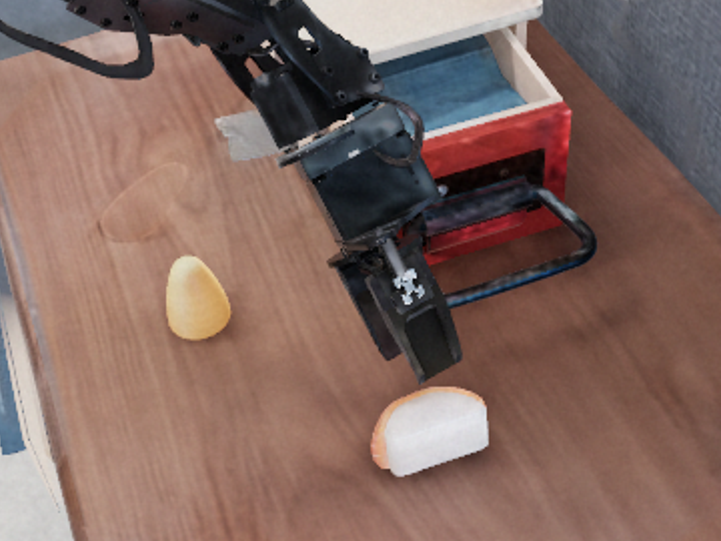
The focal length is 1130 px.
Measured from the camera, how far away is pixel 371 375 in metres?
0.586

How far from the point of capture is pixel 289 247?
653 mm

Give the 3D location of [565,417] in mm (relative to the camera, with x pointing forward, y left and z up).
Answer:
(561, -101, -72)

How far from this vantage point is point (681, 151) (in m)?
0.684

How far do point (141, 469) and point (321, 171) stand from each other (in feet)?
0.606

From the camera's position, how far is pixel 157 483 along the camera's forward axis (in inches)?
21.66

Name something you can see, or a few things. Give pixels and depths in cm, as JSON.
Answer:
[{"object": "salmon sushi", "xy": [407, 427], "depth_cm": 52.4}, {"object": "red fronted wooden drawer", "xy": [485, 165], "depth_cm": 59.4}, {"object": "egg shaped toy", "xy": [187, 281], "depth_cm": 58.8}]

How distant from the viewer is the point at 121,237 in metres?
0.669

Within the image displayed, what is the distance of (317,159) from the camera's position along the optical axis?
480 mm

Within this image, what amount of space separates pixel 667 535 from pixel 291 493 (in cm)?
17.3

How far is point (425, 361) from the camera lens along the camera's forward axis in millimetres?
480

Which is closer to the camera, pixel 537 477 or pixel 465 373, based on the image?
pixel 537 477

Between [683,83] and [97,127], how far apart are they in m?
0.370

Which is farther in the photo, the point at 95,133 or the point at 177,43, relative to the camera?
the point at 177,43

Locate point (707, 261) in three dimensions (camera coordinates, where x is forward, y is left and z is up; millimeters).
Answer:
(624, -189, 5)

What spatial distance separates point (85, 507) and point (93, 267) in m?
0.162

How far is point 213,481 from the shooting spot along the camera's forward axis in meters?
0.549
